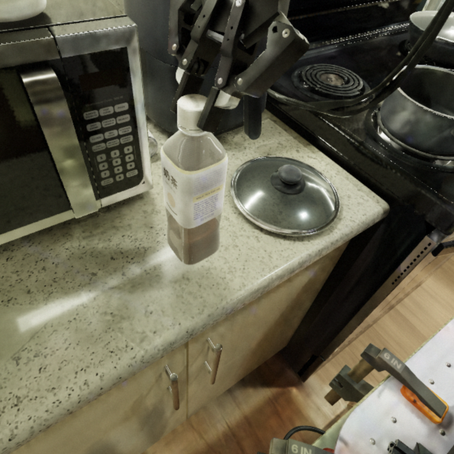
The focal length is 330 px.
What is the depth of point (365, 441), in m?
0.384
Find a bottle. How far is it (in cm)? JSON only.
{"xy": [206, 171], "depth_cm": 31.8}
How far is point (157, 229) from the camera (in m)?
0.526
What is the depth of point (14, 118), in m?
0.353
